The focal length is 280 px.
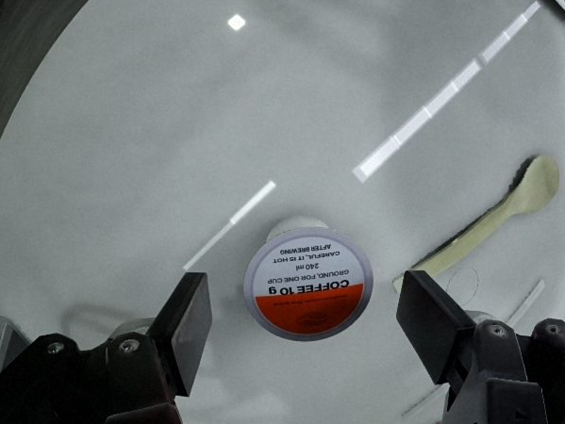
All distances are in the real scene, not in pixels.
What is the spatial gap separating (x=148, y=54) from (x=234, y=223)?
4.13 inches

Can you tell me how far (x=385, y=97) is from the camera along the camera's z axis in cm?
13.1

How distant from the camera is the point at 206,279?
0.091 meters

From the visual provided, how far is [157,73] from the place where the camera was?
0.412 ft

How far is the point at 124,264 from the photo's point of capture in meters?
0.148

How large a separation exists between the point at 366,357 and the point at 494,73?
0.203m

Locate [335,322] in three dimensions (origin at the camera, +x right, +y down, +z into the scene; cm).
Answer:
(2.1, 4.4, 10.5)

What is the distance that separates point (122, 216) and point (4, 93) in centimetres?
168.3

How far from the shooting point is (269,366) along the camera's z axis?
0.542 feet

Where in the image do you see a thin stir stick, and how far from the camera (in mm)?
[519, 312], 162 mm

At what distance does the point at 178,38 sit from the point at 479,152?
18.1 centimetres

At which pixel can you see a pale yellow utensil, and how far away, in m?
(537, 182), 0.139 m

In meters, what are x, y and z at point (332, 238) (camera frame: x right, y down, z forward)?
(0.017, 0.009, 0.097)

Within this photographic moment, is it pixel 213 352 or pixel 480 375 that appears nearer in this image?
pixel 480 375

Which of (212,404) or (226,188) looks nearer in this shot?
(226,188)

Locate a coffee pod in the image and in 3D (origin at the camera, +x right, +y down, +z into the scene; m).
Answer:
[318,298], at (0.013, 0.032, 0.101)

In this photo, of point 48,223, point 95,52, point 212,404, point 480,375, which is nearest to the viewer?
point 480,375

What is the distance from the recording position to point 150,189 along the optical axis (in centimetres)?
13.9

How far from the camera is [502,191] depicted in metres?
0.142

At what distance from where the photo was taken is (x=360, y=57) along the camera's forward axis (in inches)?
4.95
